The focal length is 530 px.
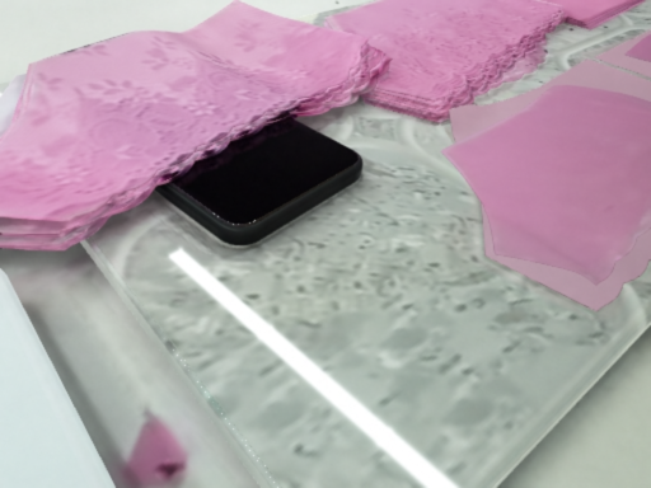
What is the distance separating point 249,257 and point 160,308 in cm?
3.7

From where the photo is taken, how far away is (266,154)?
0.752 feet

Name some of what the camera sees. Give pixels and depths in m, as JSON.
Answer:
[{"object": "black phone", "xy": [295, 167], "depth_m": 0.223}]

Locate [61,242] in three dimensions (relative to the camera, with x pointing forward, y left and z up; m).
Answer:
(0.184, 0.091, 0.001)

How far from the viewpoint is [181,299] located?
0.177 meters

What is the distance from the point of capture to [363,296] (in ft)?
0.600

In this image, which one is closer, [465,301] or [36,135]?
[465,301]

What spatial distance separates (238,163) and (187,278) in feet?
0.199

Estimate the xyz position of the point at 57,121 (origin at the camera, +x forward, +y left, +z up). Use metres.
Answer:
(0.230, 0.116, 0.053)

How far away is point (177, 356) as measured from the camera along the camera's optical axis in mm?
160

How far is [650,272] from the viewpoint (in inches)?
7.91

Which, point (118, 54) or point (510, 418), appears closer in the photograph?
point (510, 418)

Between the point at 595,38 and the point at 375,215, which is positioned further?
the point at 595,38

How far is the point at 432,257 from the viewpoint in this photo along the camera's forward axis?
20.0 centimetres

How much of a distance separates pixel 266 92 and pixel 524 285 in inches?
5.92

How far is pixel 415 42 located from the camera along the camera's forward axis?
339 mm

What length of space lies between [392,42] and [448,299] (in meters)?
0.211

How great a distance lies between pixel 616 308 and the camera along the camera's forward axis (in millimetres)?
186
